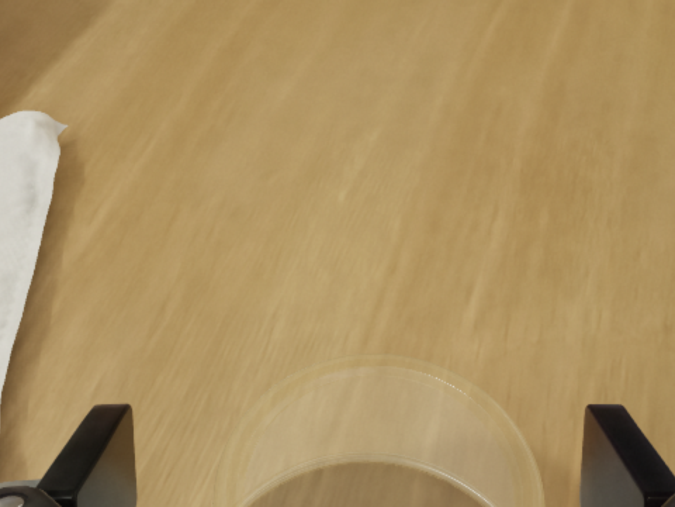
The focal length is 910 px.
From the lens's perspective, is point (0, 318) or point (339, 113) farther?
point (339, 113)

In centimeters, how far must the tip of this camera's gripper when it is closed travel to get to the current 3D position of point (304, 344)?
8.5

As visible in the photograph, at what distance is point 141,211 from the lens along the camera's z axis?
1.012 ft

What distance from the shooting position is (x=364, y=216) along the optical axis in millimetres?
307

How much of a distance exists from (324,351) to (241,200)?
0.227 feet

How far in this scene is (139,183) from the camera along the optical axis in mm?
318

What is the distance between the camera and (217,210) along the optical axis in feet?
1.014

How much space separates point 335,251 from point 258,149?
0.185ft

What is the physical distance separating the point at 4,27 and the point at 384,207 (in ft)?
0.610

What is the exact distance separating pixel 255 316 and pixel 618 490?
0.486ft

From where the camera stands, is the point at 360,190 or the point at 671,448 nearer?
the point at 671,448

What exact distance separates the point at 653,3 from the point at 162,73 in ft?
0.692

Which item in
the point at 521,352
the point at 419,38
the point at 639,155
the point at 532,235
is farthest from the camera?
the point at 419,38

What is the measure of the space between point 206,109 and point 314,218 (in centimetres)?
7.1

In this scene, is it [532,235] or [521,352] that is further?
[532,235]

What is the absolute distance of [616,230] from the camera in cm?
30.3

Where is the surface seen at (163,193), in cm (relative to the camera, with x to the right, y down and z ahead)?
(-6.0, -2.1, 31.4)

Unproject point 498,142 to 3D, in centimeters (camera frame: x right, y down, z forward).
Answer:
(5.9, -4.0, 33.2)

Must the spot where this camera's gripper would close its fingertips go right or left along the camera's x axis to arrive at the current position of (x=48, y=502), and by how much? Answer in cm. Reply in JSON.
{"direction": "left", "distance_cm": 4.5}

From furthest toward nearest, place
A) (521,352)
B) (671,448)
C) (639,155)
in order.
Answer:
(639,155) → (521,352) → (671,448)

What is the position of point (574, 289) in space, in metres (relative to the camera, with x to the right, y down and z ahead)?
(0.074, 0.011, 0.286)

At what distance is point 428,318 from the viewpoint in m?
0.278

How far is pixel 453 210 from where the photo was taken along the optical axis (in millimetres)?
309

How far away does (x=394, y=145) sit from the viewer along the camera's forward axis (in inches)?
13.03

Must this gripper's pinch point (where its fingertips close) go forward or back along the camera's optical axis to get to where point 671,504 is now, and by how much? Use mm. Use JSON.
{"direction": "back", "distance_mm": 60}

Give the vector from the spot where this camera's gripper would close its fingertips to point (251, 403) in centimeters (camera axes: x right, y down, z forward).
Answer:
(-2.8, 0.8, 7.0)

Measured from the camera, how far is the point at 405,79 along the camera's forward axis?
357 millimetres
